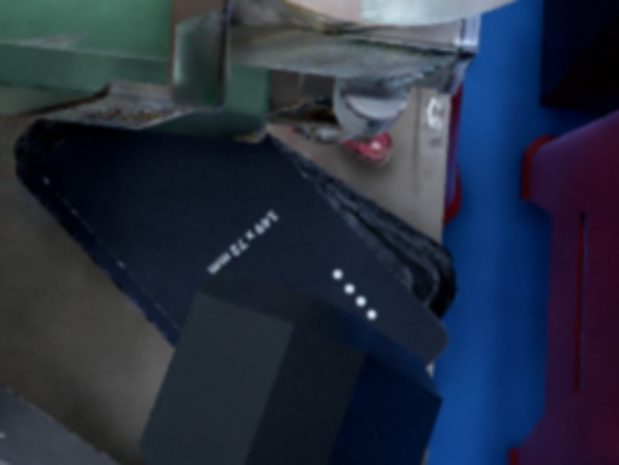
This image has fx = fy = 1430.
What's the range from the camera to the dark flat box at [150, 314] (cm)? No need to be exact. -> 51 cm
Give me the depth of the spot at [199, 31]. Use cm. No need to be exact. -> 35 cm
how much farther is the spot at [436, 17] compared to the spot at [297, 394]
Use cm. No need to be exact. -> 5 cm
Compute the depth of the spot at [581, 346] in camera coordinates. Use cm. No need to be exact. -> 123 cm
